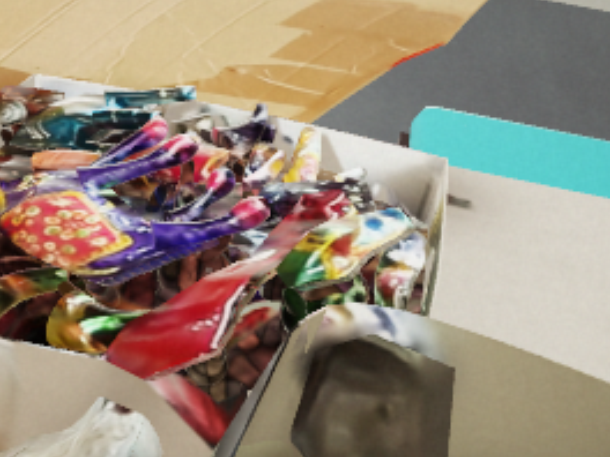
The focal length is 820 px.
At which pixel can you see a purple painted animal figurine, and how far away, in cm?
[68, 234], 38.9 cm

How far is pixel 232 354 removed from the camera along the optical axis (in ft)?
1.400

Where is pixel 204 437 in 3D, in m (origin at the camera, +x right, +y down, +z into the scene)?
(-0.050, 0.104, 0.404)

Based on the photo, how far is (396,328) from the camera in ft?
1.310

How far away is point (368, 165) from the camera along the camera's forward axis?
570 mm

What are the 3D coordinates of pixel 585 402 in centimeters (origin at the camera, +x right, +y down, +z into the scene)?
(12.8, 8.0, 39.3)

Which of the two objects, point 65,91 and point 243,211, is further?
point 65,91

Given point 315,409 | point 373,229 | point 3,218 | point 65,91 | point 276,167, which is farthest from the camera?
point 65,91

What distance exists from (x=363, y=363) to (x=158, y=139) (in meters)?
0.187

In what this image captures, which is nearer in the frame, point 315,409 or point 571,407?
point 315,409

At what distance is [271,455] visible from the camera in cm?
40.2

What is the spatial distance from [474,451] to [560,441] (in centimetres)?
4.0

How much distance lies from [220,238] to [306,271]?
0.171ft

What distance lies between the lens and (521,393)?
0.398 meters

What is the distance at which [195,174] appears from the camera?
1.584 feet

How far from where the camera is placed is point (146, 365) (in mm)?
355

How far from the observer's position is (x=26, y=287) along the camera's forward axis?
0.407 metres

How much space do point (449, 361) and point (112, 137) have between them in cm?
28.0
